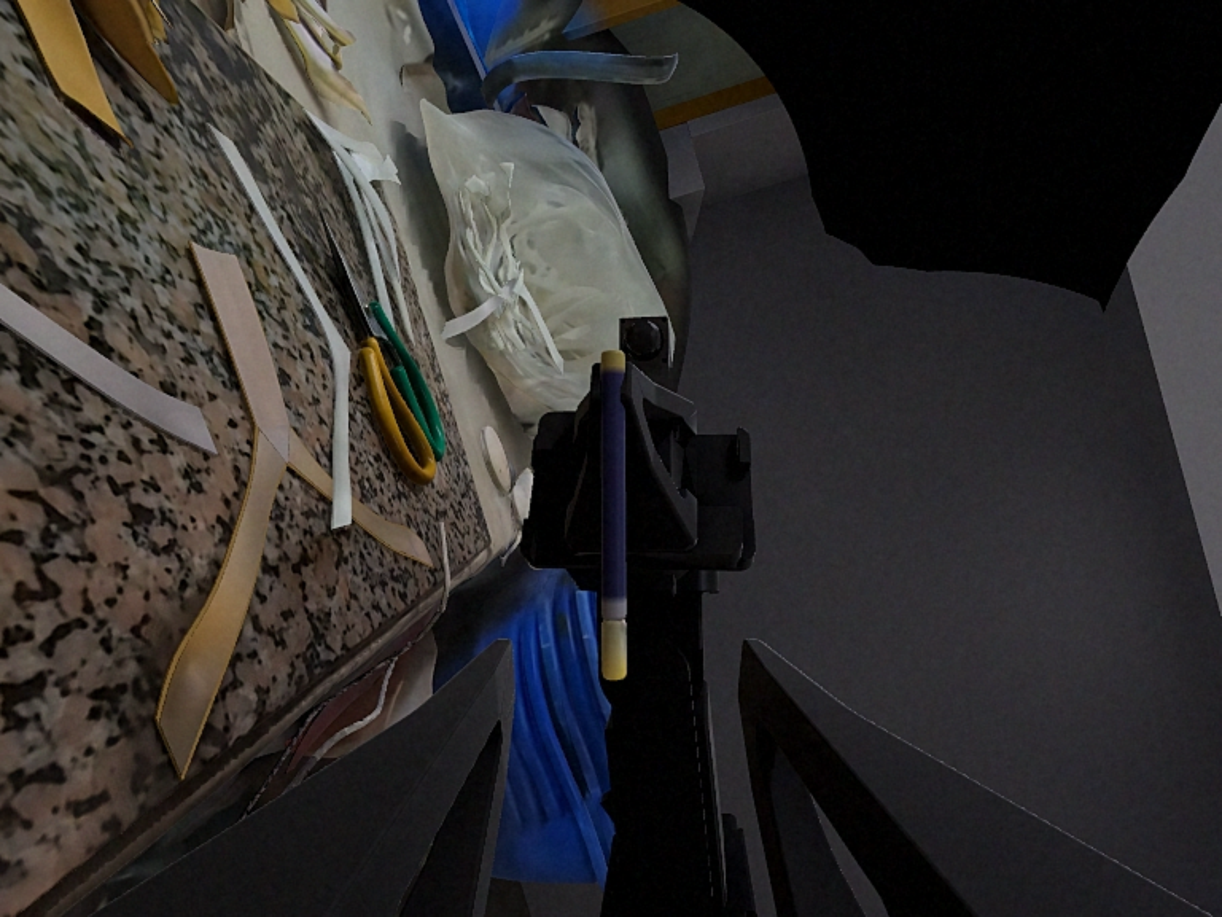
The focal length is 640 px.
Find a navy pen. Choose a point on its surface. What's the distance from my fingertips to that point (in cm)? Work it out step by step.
Where the fingertips would meet: at (626, 666), depth ≈ 12.2 cm
Navy pen: at (614, 639), depth ≈ 20.3 cm
Ahead = object depth − fingertip depth = 20.3 − 12.2 = 8.1 cm
Right of the fingertips ≈ -0.2 cm
Down from the fingertips ≈ 1.8 cm
Total distance = √(ahead² + right² + down²) = √(8.1² + (-0.2)² + 1.8²) = 8.3 cm
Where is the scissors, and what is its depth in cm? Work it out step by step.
Position in the image: (373, 320)
Edge pixels: (335, 237), (432, 480)
Size in pixels = √((432 − 335)² + (480 − 237)²) = 262 px
Physical size ≈ 17.1 cm
Depth = focal length × physical size / size in pixels = 640 × 17.1 / 262 = 41.8 cm
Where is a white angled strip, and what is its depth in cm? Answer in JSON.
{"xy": [342, 384], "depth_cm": 37.4}
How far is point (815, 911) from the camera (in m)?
0.091
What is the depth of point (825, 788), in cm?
7.8
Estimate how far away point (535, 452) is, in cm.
30.2
